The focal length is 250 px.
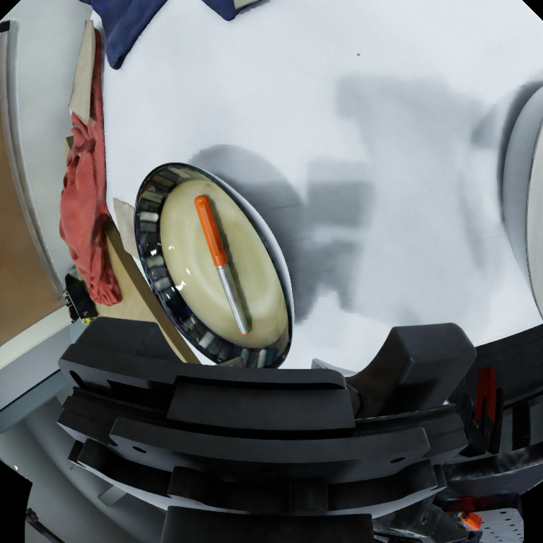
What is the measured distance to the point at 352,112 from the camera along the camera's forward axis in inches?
5.16

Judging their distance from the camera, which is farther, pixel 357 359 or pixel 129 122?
pixel 129 122

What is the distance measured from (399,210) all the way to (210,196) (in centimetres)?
15.2

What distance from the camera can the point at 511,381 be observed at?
68.2 cm

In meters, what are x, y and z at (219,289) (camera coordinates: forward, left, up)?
(0.269, 0.056, -0.019)

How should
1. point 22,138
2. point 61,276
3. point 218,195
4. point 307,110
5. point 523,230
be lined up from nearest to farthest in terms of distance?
point 523,230, point 307,110, point 218,195, point 22,138, point 61,276

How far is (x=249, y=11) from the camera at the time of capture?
124 mm

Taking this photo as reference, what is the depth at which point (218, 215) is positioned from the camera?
0.220 meters

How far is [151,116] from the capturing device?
24.2cm

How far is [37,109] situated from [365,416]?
0.821 meters

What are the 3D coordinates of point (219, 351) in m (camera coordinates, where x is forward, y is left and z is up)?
(0.263, 0.056, -0.086)

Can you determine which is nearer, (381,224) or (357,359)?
(381,224)

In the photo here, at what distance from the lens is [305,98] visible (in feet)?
0.470

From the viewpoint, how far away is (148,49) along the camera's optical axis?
196 millimetres

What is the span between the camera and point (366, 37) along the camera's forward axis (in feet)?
0.326

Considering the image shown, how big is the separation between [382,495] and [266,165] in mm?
200

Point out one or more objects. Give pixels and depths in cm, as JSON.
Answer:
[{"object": "beige folded paper", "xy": [82, 69], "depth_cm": 24.1}, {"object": "red cloth", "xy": [90, 200], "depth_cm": 39.2}]

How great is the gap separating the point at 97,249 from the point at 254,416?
2.008 feet
